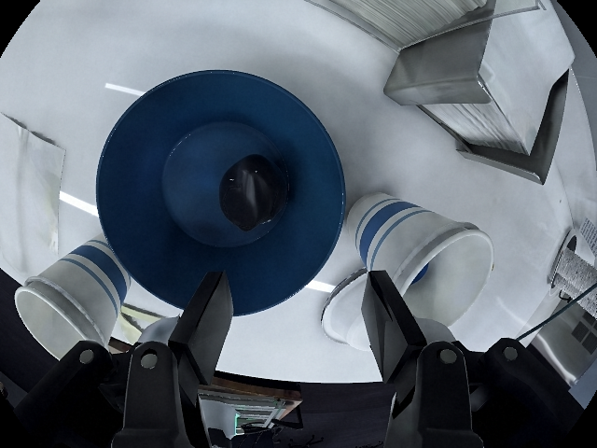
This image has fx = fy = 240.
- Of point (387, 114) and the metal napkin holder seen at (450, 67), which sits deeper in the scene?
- Looks like point (387, 114).
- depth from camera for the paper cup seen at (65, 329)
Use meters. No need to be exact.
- 0.12m or so.
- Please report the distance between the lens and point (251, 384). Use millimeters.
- Looks like 594mm.
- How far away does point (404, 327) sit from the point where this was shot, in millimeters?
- The camera is 54mm from point (404, 327).
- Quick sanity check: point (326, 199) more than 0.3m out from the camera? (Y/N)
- N
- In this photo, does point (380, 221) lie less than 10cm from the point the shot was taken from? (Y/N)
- N
